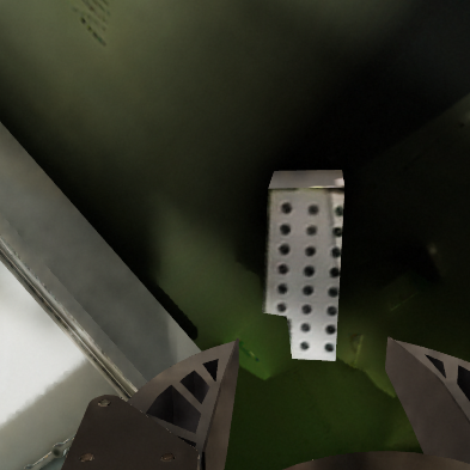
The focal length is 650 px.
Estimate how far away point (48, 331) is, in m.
0.294
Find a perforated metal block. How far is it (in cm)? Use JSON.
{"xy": [318, 238], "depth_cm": 25.1}
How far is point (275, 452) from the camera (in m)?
0.328
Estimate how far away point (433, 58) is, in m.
0.256
